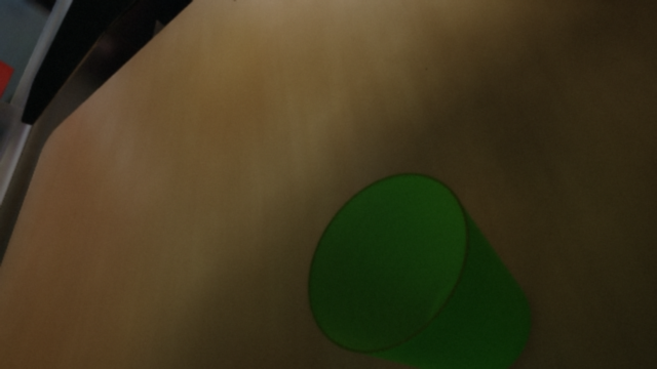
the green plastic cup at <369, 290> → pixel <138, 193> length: 410 mm.
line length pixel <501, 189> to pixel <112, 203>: 475 mm.
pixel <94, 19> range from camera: 183 mm.
